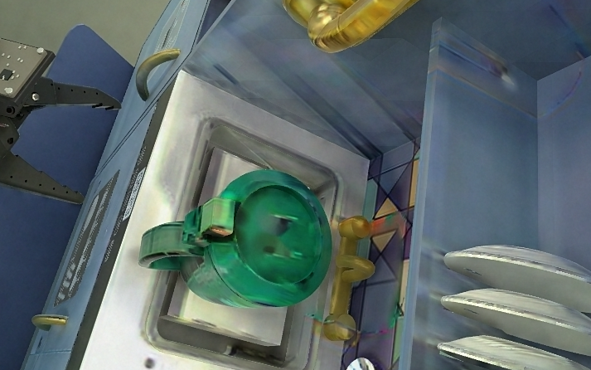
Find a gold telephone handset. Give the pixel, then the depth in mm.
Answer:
(378, 6), 325 mm

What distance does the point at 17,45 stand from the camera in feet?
0.952

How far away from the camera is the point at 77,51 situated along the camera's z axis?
0.902 meters

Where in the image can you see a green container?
(159, 239)

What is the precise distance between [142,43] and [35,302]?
0.921 meters

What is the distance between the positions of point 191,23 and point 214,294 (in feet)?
0.966

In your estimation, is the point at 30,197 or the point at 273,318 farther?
the point at 30,197

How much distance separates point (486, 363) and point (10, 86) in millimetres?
304

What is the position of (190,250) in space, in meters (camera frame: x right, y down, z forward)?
(-0.074, 0.046, 0.381)

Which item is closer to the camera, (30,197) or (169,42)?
(169,42)

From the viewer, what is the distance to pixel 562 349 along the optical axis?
1.040ft

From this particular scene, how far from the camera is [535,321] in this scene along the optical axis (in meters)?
0.316

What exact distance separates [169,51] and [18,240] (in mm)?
421

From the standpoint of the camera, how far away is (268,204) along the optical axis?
40.5 centimetres

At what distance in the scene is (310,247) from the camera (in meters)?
0.414

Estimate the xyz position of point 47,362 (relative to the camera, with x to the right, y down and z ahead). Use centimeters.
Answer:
(-25.3, 18.0, 55.7)

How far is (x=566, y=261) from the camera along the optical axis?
10.49 inches

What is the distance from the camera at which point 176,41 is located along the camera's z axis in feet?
1.995

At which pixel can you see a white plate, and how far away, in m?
[515, 318], 0.322 m

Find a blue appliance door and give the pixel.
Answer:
[64,321]

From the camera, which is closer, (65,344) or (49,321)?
(65,344)
